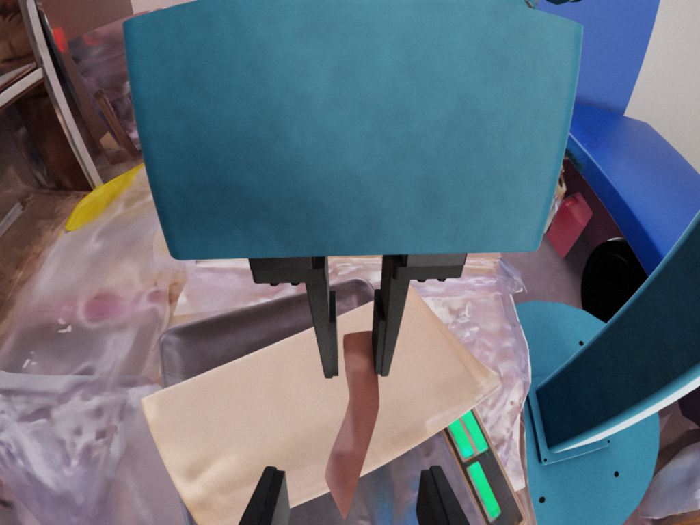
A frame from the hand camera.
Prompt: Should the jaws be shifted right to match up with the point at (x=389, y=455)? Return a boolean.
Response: True

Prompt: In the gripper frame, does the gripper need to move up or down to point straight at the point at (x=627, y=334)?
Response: Go down.

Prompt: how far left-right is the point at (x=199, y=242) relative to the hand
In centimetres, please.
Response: 5.2 cm left, roughly.

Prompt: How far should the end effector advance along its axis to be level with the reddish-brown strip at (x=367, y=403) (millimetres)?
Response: I'd say 56 mm.

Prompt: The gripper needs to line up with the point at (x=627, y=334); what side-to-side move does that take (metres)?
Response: Just about 0.357 m right.

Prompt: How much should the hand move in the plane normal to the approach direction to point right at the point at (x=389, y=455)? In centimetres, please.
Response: Shift 2.4 cm right and 4.9 cm down.

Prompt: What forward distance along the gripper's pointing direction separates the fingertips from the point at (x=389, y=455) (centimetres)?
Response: About 8.9 cm along the axis.

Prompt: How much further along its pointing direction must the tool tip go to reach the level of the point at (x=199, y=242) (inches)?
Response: Close to 0.4 in.

